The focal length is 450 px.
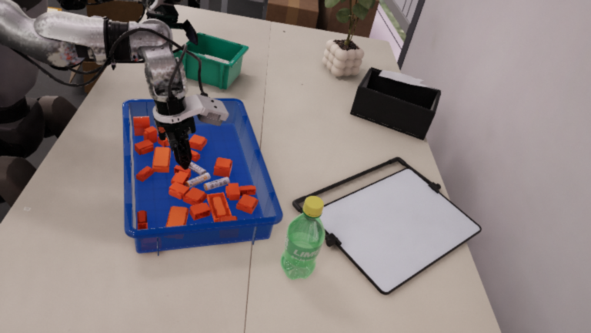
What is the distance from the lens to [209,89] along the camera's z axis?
1129mm

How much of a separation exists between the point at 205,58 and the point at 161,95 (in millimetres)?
390

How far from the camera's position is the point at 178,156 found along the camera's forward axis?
77.9 cm

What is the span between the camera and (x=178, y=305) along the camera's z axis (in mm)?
664

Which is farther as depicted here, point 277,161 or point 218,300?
point 277,161

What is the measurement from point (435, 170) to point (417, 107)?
159mm

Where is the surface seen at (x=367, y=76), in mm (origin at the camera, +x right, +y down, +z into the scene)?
(184, -229, 1150)

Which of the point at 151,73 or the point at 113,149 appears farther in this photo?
the point at 113,149

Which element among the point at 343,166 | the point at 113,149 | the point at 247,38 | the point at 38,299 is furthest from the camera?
the point at 247,38

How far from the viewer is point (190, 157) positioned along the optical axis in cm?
79.4

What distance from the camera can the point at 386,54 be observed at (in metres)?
1.48

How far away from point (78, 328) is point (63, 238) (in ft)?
0.55

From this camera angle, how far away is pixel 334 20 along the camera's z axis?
6.942ft

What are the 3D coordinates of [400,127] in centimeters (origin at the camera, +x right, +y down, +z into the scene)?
(26.1, -9.7, 112.0)

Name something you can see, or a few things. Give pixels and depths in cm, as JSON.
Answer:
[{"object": "long orange block", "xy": [216, 205], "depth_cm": 80.8}, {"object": "green bottle", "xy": [308, 246], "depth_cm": 66.7}, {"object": "black box", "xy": [376, 95], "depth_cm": 109.7}, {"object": "green plant", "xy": [347, 58], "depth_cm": 126.7}, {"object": "whiteboard", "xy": [388, 244], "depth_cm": 82.1}]

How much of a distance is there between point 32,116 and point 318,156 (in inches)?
25.53

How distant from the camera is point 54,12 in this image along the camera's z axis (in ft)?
2.18

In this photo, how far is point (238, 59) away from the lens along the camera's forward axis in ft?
3.66
